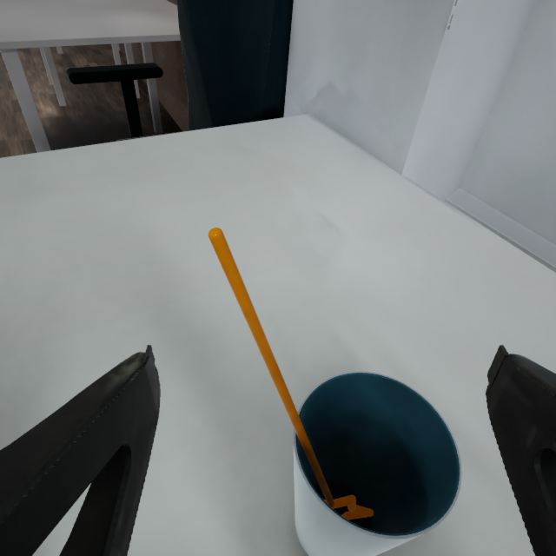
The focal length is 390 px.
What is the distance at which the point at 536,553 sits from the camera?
0.237 ft

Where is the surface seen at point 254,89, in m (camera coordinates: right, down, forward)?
(-0.058, -0.470, 0.971)

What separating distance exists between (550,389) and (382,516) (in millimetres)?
223

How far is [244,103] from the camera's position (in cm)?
102.3

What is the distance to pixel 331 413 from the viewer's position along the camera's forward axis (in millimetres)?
229

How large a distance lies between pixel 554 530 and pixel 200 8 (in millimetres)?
1264

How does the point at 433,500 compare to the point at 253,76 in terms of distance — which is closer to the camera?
the point at 433,500

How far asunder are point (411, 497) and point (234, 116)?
1.039 meters

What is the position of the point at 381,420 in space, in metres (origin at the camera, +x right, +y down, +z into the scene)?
(0.061, 0.085, 0.230)

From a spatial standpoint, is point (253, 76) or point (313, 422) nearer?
point (313, 422)

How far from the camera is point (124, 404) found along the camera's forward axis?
2.80 inches

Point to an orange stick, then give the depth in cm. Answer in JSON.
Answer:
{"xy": [241, 288], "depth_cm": 11.9}

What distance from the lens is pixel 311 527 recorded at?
201mm

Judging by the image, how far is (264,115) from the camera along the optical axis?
3.254 ft

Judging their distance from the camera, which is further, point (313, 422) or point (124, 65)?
point (124, 65)

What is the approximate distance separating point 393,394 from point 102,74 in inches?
52.07

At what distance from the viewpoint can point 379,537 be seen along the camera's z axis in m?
0.155

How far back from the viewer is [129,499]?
0.074m
